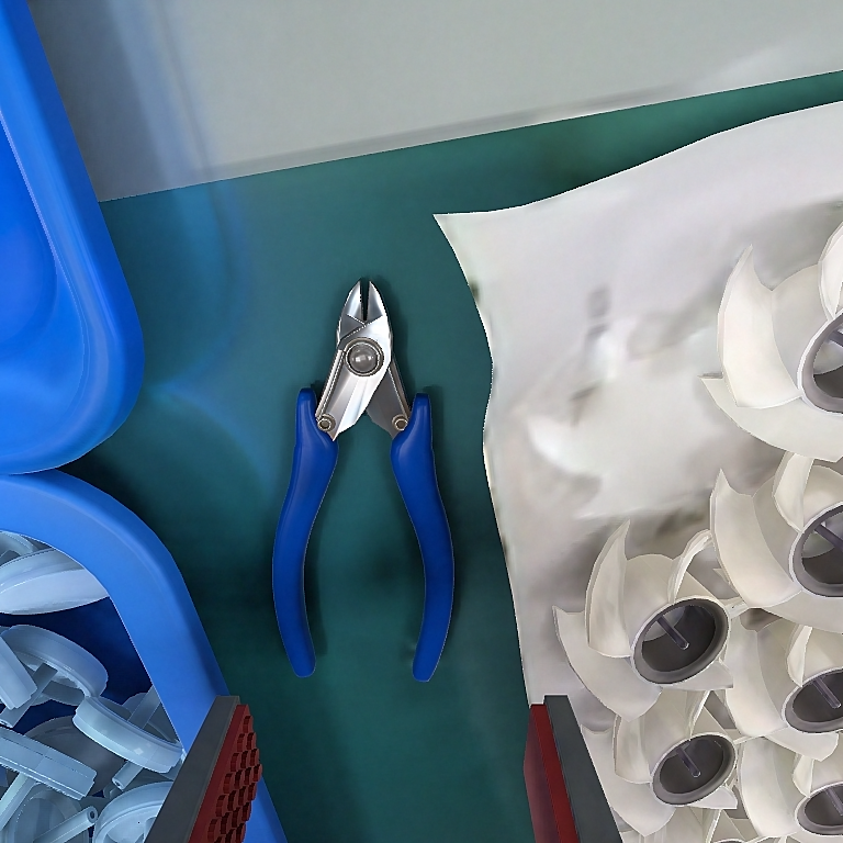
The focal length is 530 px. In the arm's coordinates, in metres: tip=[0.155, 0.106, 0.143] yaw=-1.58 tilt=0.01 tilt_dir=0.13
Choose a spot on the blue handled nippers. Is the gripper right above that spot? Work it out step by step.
Blue handled nippers: at (360, 348)
Going straight down, the gripper lands at: (401, 578)
Gap right in the picture ≈ -0.009 m
Gap up in the picture ≈ 0.074 m
Picture right, in the arm's axes = (cos(yaw), sin(yaw)) = (cos(-1.58), sin(-1.58)) = (-0.009, -1.000)
Picture up, in the arm's axes = (-sin(yaw), cos(yaw)) = (1.000, -0.009)
Move = gap right × picture right + gap up × picture up = -0.009 × (-0.009, -1.000) + 0.074 × (1.000, -0.009) = (0.074, 0.008) m
Goal = tip + move = (0.155, 0.106) + (0.074, 0.008) = (0.229, 0.114) m
Length of the move = √(0.074² + 0.008²) = 0.074 m
Lined up (within 0.02 m)? 0.074 ≥ 0.02, so no
